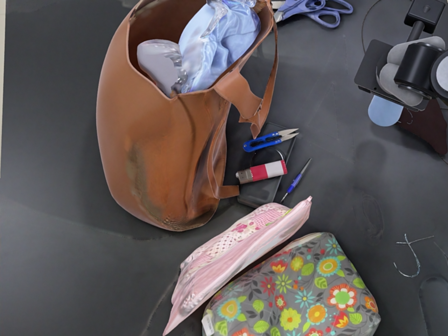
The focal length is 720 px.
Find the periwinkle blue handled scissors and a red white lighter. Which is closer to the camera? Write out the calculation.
Periwinkle blue handled scissors: at (314, 15), depth: about 129.0 cm
Red white lighter: at (251, 175), depth: about 116.3 cm
Comparison: 116.3 < 129.0
Answer: red white lighter
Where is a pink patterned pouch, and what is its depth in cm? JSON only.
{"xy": [224, 257], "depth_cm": 103.1}
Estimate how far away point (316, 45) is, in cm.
128.3
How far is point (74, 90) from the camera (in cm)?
127.5
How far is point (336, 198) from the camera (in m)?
1.185
